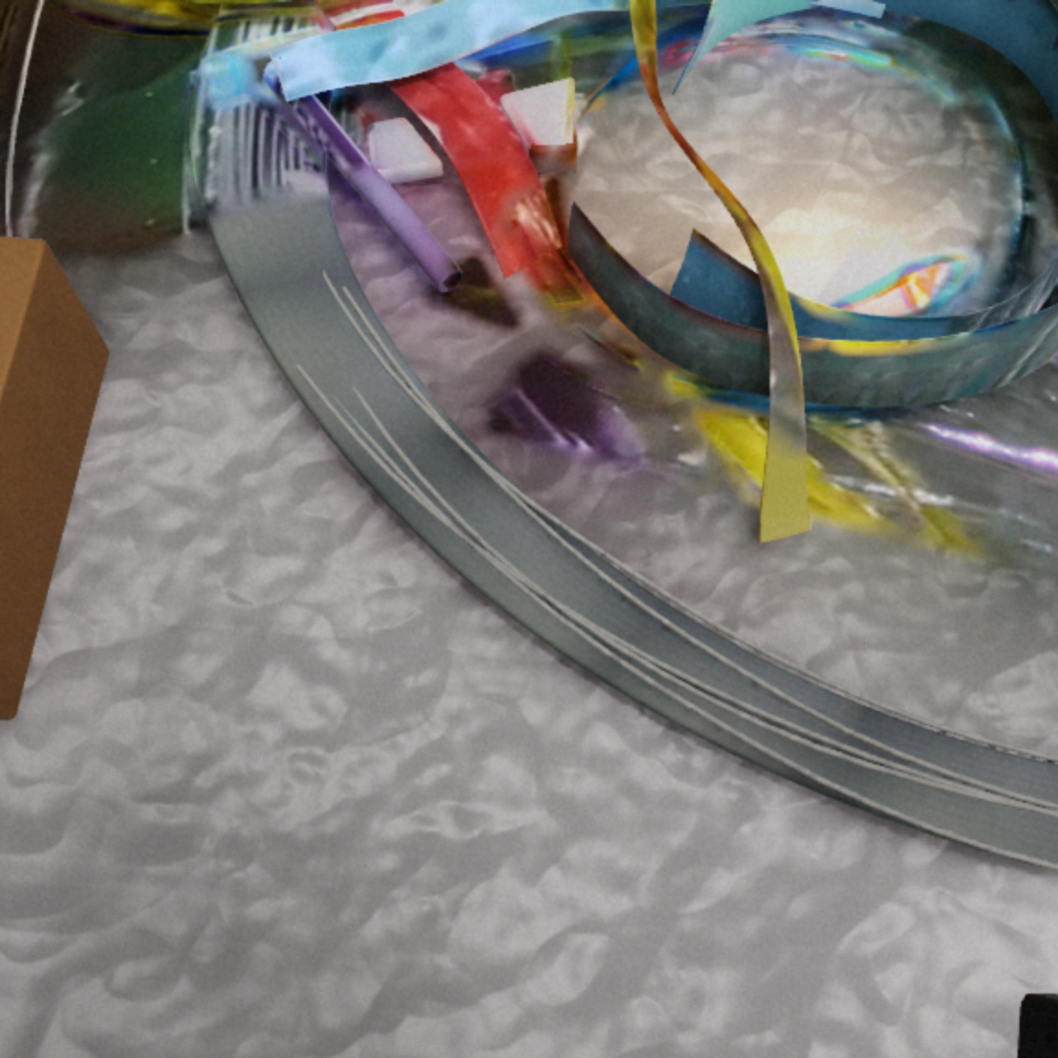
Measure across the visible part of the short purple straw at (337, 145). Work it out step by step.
Real span ≈ 6.3 cm
Endpoints: (268, 62), (455, 286)
Apparent span = sqrt((455 - 268)^2 + (286 - 62)^2) = 292 px
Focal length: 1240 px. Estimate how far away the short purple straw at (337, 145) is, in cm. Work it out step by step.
Distance from the camera = focal length * real span / apparent span = 1240 * 6.3 / 292 = 26.8 cm
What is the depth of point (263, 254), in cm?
25.3
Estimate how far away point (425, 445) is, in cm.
23.6
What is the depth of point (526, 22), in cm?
26.1
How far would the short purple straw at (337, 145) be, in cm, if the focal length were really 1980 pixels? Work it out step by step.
Distance from the camera = focal length * real span / apparent span = 1980 * 6.3 / 292 = 42.7 cm
